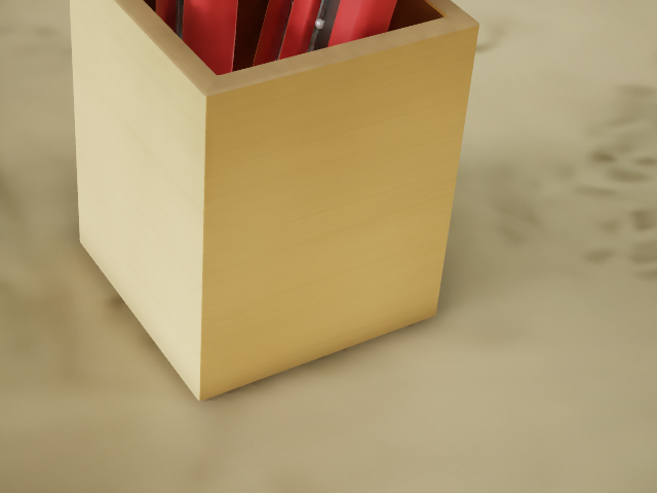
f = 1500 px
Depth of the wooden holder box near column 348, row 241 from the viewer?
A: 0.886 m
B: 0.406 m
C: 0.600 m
B: 0.406 m
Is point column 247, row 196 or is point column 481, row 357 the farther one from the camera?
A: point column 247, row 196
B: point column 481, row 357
B: point column 481, row 357
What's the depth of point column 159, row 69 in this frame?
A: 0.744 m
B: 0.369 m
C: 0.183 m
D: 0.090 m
B: 0.369 m
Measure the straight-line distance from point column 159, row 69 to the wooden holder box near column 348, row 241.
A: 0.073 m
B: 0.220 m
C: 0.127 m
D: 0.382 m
A: 0.073 m
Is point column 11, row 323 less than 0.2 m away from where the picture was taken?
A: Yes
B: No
B: No
